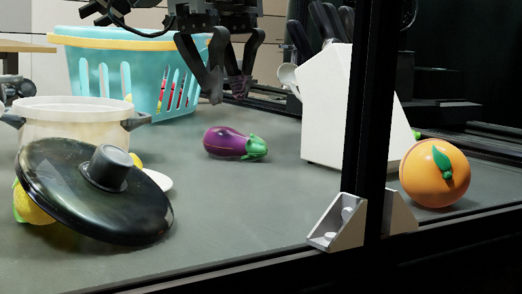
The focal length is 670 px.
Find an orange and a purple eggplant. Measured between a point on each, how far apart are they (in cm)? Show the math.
Orange: pixel (442, 171), depth: about 55.1 cm
Purple eggplant: pixel (230, 143), depth: about 71.2 cm
Offset in the image plane: about 18.3 cm
Depth offset = 71.2 - 55.1 = 16.1 cm
Distance = sqrt(offset in the image plane^2 + depth offset^2) = sqrt(18.3^2 + 16.1^2) = 24.4 cm
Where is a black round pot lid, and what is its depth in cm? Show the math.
Position in the image: (133, 201)
Edges: (19, 149), (171, 226)
Size in pixels = sqrt((171 - 19)^2 + (226 - 149)^2) = 170 px
True size: about 11.1 cm
Depth = focal length * true size / size in pixels = 670 * 11.1 / 170 = 43.7 cm
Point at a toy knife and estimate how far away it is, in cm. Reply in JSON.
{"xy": [296, 35], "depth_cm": 73.4}
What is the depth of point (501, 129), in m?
0.991
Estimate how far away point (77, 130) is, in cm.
61.7
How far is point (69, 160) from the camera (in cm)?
45.1
